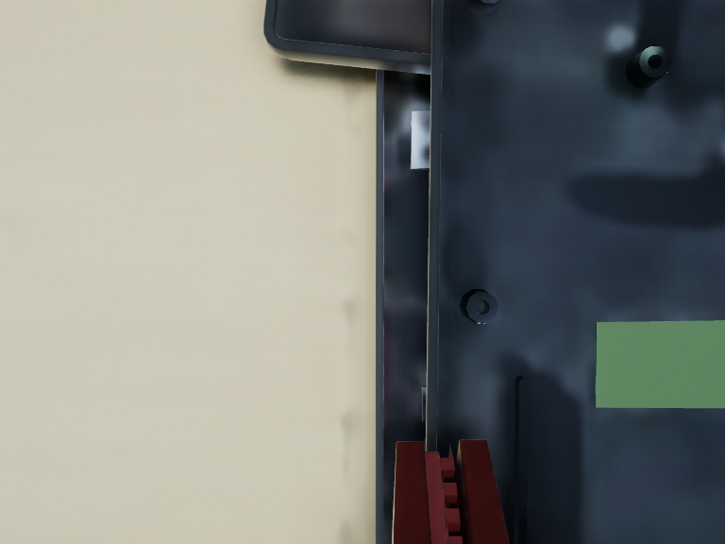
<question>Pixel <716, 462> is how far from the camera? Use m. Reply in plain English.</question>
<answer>Pixel <716, 462> appears at a camera distance of 0.127 meters.</answer>
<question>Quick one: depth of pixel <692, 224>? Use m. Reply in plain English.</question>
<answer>The distance from the camera to pixel <692, 224> is 0.128 meters.</answer>
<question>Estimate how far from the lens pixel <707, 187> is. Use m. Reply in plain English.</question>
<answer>From the look of it, pixel <707, 187> is 0.128 meters from the camera.</answer>
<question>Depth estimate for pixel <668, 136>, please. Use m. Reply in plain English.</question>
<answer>Pixel <668, 136> has a depth from the camera of 0.128 meters.</answer>
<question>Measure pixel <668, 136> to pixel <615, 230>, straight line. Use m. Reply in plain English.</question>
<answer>Between pixel <668, 136> and pixel <615, 230>, the distance is 0.018 meters.</answer>
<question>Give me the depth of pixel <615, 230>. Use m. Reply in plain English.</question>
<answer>The z-distance from the camera to pixel <615, 230> is 0.128 meters.</answer>
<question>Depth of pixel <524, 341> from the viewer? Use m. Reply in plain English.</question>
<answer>The camera sees pixel <524, 341> at a depth of 0.127 meters.</answer>
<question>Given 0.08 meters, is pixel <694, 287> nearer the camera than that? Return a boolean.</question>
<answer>False</answer>
